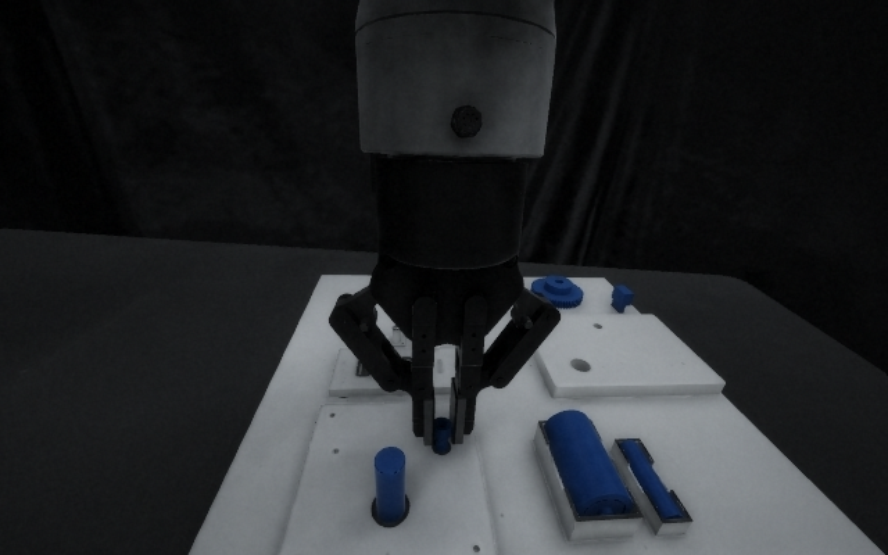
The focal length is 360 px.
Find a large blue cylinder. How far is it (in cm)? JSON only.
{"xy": [590, 455], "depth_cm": 21.3}
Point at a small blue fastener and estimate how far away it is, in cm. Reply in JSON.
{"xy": [444, 432], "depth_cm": 23.0}
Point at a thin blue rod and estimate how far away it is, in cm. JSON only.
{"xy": [637, 458], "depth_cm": 23.5}
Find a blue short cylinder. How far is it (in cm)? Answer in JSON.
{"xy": [396, 466], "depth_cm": 18.3}
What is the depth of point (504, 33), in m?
0.126
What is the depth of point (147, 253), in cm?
50.8
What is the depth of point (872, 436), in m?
0.288
